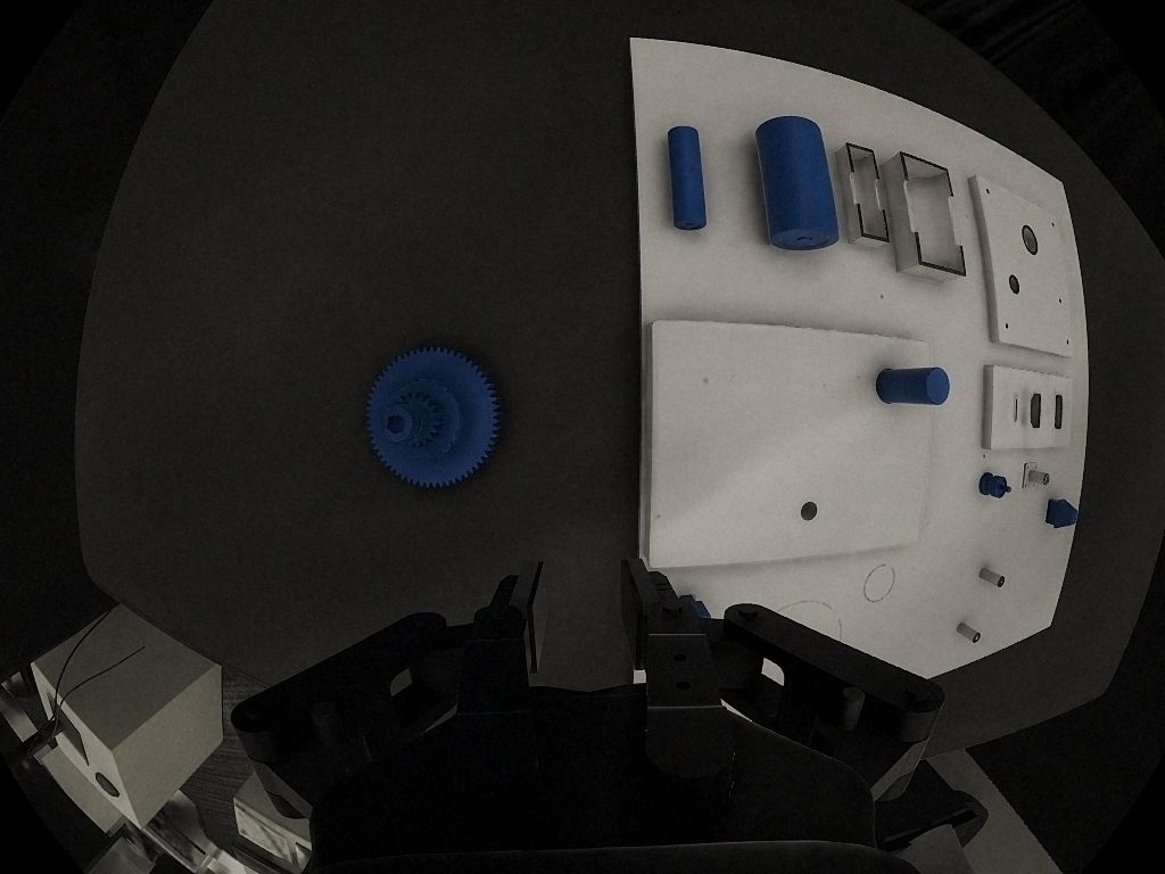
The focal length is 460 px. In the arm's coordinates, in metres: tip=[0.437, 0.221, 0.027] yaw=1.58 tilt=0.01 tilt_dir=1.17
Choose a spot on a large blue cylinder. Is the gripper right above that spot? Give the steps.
Large blue cylinder: pixel (787, 147)
Where the gripper would land: (580, 535)
Error right in the image ≈ 0.095 m
Error up in the image ≈ 0.174 m
Image right, in the arm's axes = (cos(yaw), sin(yaw)) = (cos(1.58), sin(1.58)) = (-0.009, 1.000)
Image up, in the arm's axes = (-sin(yaw), cos(yaw)) = (-1.000, -0.009)
Move = error right · image right + error up · image up = 0.095 · (-0.009, 1.000) + 0.174 · (-1.000, -0.009) = (-0.175, 0.093) m
Goal = tip + move = (0.437, 0.221) + (-0.175, 0.093) = (0.262, 0.314) m
Distance to move = √((-0.175)² + 0.093²) = 0.198 m
Lined up (within 0.02 m)? 0.198 ≥ 0.02, so no
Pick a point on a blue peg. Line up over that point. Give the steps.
Blue peg: pixel (908, 392)
Where the gripper would land: (580, 535)
Error right in the image ≈ 0.143 m
Error up in the image ≈ 0.066 m
Image right, in the arm's axes = (cos(yaw), sin(yaw)) = (cos(1.58), sin(1.58)) = (-0.009, 1.000)
Image up, in the arm's axes = (-sin(yaw), cos(yaw)) = (-1.000, -0.009)
Move = error right · image right + error up · image up = 0.143 · (-0.009, 1.000) + 0.066 · (-1.000, -0.009) = (-0.067, 0.142) m
Goal = tip + move = (0.437, 0.221) + (-0.067, 0.142) = (0.370, 0.363) m
Distance to move = √((-0.067)² + 0.142²) = 0.157 m
Already lined up (within 0.02 m)? 0.157 ≥ 0.02, so no
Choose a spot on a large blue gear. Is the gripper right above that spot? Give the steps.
Large blue gear: pixel (448, 377)
Where the gripper would land: (580, 535)
Error right in the image ≈ -0.055 m
Error up in the image ≈ 0.075 m
Image right, in the arm's axes = (cos(yaw), sin(yaw)) = (cos(1.58), sin(1.58)) = (-0.009, 1.000)
Image up, in the arm's axes = (-sin(yaw), cos(yaw)) = (-1.000, -0.009)
Move = error right · image right + error up · image up = -0.055 · (-0.009, 1.000) + 0.075 · (-1.000, -0.009) = (-0.075, -0.056) m
Goal = tip + move = (0.437, 0.221) + (-0.075, -0.056) = (0.362, 0.165) m
Distance to move = √((-0.075)² + (-0.056)²) = 0.094 m
Lined up (within 0.02 m)? 0.094 ≥ 0.02, so no
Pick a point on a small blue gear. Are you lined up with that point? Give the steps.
Small blue gear: pixel (429, 431)
Where the gripper would land: (580, 535)
Error right in the image ≈ -0.059 m
Error up in the image ≈ 0.053 m
Image right, in the arm's axes = (cos(yaw), sin(yaw)) = (cos(1.58), sin(1.58)) = (-0.009, 1.000)
Image up, in the arm's axes = (-sin(yaw), cos(yaw)) = (-1.000, -0.009)
Move = error right · image right + error up · image up = -0.059 · (-0.009, 1.000) + 0.053 · (-1.000, -0.009) = (-0.052, -0.059) m
Goal = tip + move = (0.437, 0.221) + (-0.052, -0.059) = (0.385, 0.162) m
Distance to move = √((-0.052)² + (-0.059)²) = 0.079 m
Lined up (within 0.02 m)? 0.079 ≥ 0.02, so no
